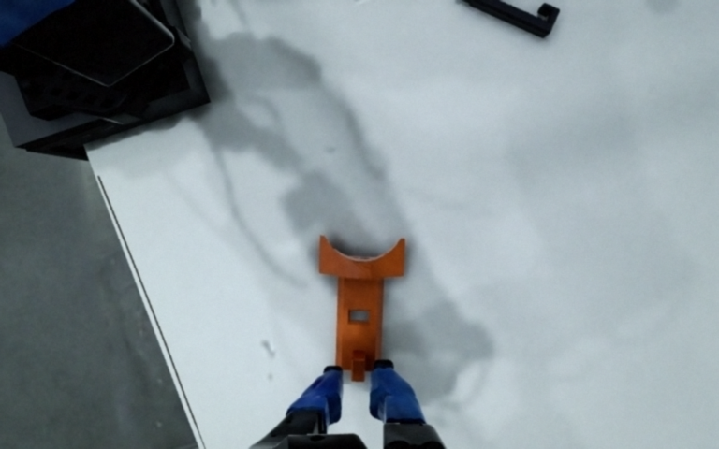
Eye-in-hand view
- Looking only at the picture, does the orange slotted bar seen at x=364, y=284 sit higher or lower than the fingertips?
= Higher.
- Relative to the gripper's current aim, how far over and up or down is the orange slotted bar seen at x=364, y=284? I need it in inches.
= right by 0.0; up by 1.7
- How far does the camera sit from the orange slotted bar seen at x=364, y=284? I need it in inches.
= 7.8
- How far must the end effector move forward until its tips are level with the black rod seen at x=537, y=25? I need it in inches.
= 1.2
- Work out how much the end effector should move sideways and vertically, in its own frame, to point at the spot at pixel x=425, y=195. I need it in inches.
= right by 1.5; up by 3.9
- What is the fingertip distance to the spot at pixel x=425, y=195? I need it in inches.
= 4.4
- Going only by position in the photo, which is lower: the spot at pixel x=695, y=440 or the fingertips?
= The spot at pixel x=695, y=440.
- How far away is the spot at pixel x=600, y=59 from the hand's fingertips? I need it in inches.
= 9.2
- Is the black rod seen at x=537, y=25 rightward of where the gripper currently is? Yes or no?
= Yes.
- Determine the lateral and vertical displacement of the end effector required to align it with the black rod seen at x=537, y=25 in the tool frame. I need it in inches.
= right by 4.0; up by 7.7
